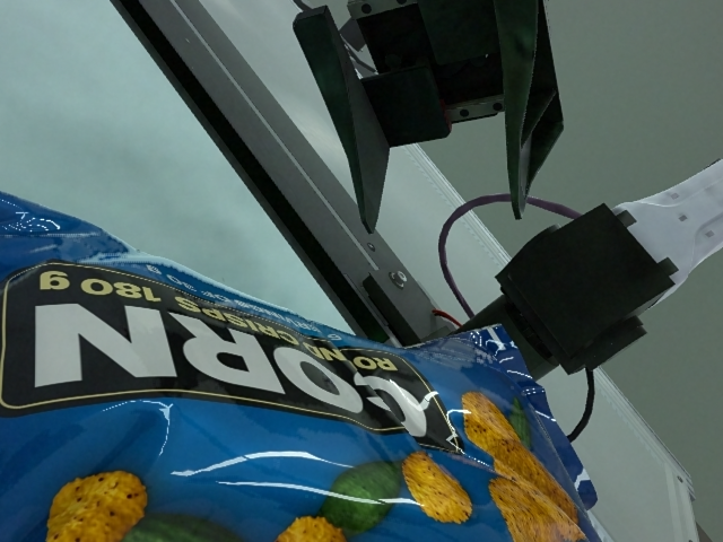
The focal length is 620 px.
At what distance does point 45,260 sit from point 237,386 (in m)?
0.067

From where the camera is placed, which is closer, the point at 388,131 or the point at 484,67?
the point at 484,67

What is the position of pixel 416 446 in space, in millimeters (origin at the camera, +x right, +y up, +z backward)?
(16, -51, -180)

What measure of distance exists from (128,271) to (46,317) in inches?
1.36

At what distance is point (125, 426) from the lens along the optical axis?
134 mm

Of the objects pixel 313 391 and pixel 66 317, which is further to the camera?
pixel 313 391

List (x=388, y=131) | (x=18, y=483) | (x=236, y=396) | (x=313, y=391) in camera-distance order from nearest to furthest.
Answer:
(x=18, y=483) < (x=236, y=396) < (x=313, y=391) < (x=388, y=131)

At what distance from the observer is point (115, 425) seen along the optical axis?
133 millimetres

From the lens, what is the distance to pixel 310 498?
0.140 m

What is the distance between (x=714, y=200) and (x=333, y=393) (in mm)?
329

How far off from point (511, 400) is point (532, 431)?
15 mm

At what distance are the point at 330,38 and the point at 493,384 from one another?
19.8 cm

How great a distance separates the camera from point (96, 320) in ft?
0.515

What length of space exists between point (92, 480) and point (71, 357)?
0.104ft

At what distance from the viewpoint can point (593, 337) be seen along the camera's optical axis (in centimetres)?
36.9

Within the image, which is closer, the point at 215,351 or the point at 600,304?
the point at 215,351

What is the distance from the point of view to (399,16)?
34.8cm

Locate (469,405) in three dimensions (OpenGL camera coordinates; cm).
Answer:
(4.0, -5.0, -23.0)

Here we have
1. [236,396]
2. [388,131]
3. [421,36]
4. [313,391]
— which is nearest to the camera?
[236,396]

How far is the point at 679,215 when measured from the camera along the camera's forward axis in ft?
1.297

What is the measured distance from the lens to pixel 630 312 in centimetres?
36.5

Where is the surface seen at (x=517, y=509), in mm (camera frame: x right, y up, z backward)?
(47, -72, -188)

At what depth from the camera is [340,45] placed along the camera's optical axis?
1.110 ft
